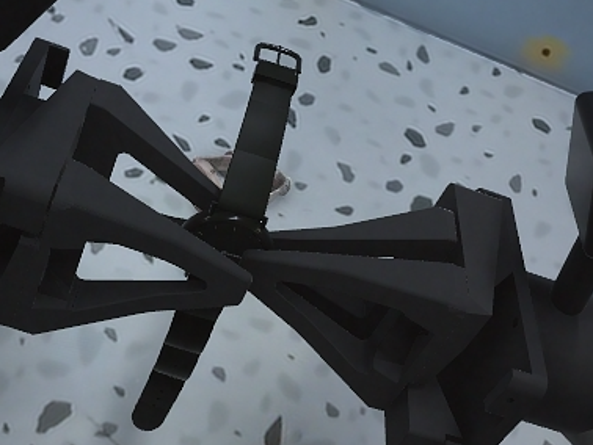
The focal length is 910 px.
Measured from the camera, the black wristwatch seen at (247, 193) is 321 mm away.
For point (430, 141) versus point (30, 311), closer to the camera is point (30, 311).
From the look of it, point (110, 138) is 323 mm from the camera.
Seen from the camera, point (570, 347) lies at a depth of 336 mm.
